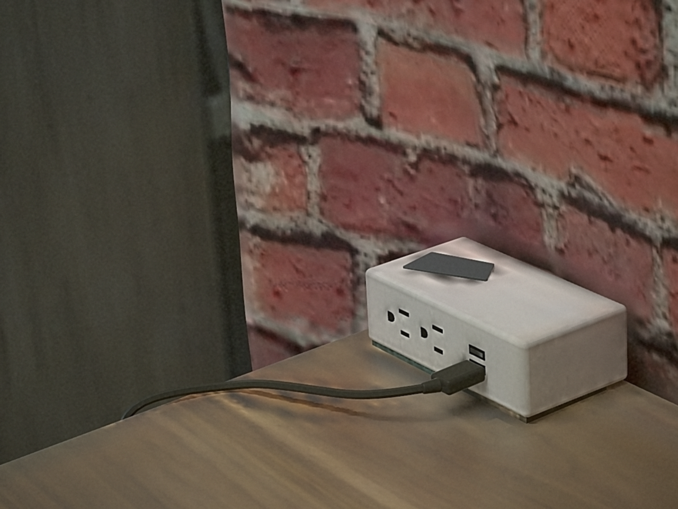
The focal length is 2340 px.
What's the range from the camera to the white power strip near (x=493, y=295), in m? About 1.3 m.
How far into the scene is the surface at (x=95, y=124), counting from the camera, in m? About 2.7 m.
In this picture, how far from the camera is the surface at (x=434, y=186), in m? About 1.4 m.
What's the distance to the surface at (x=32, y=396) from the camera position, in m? About 2.7 m.
